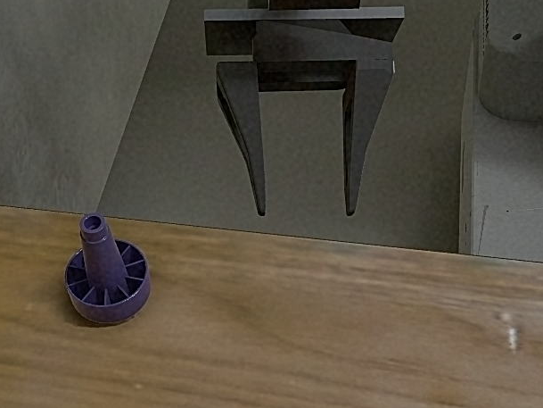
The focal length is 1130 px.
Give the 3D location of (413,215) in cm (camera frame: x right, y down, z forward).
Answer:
(20.3, 1.7, 162.0)

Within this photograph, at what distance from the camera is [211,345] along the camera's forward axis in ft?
1.565

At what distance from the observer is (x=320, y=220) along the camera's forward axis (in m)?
1.623

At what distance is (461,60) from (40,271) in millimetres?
1393

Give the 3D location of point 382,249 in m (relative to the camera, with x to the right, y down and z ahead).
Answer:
(0.050, 0.020, 0.505)

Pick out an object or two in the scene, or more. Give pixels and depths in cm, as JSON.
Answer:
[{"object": "dark purple plastic knob", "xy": [117, 267], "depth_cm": 47.4}]

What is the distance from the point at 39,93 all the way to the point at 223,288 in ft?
3.069

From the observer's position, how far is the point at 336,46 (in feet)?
1.898

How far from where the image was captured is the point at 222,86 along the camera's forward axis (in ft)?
1.875

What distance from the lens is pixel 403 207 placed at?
163.0 cm

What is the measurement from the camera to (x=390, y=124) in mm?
1733

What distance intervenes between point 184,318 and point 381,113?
1.292 m

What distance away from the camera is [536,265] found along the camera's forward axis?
0.496 m

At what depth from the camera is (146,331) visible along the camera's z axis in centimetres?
48.3

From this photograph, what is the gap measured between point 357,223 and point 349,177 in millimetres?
1033
